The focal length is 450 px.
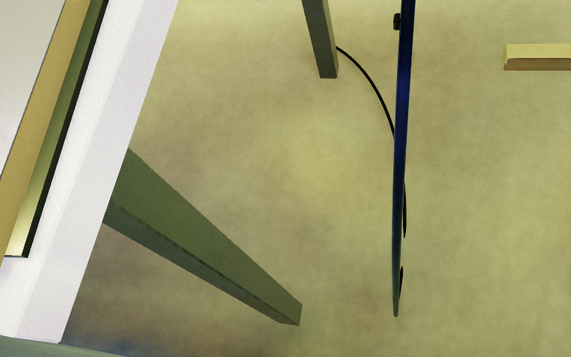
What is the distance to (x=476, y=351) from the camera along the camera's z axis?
73.9cm

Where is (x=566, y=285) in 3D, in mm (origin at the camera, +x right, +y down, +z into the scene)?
(471, 179, 751)

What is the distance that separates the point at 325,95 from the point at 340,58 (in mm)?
108

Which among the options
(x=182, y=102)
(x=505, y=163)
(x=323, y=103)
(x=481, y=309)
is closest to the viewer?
(x=481, y=309)

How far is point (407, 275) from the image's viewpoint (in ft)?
2.67

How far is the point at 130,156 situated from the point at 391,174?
68.8 cm

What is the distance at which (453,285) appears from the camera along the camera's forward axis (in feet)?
2.59

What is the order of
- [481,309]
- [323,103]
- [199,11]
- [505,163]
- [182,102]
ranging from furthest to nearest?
[199,11] > [182,102] > [323,103] > [505,163] > [481,309]

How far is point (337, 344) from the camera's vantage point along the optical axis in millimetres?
790

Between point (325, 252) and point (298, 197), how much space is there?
0.428ft

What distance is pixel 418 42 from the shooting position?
1023 millimetres

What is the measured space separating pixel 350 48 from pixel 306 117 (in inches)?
8.14

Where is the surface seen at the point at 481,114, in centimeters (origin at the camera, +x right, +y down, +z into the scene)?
(40.0, -13.0, 91.4)

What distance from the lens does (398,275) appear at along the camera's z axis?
1.239 feet

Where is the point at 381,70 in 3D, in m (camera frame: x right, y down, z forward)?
(0.218, -0.245, 1.013)

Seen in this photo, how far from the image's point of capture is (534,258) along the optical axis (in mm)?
779

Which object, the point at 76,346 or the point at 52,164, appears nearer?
the point at 52,164

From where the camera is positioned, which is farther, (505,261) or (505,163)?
(505,163)

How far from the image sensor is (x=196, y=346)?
843mm

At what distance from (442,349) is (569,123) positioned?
50.1 centimetres

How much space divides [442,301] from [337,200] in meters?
0.27

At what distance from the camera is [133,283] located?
0.93 metres
